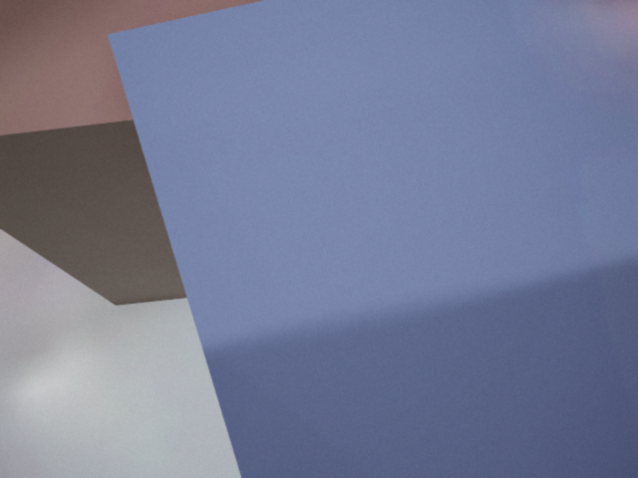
Input: I'd like the distance from the camera to the point at (x=95, y=234).
(A) 21.5 inches
(B) 33.9 inches
(C) 13.6 inches
Output: (A)
Input: Range to the point at (x=225, y=230)?
(A) 37.8 inches
(B) 23.1 inches
(C) 14.2 inches
Output: (C)
Input: How far apart are the point at (x=424, y=51) and the point at (x=390, y=340) in real space, point to point?
(A) 11.2 inches
(B) 2.7 inches
(C) 5.5 inches
(D) 22.8 inches
Output: (B)
Input: Give me the range from the camera to the point at (x=437, y=117).
(A) 26.5 inches
(B) 14.3 inches
Output: (B)
Input: Find the distance between the point at (x=390, y=340) and the camera.
(A) 21.1 inches
(B) 13.8 inches
Output: (B)
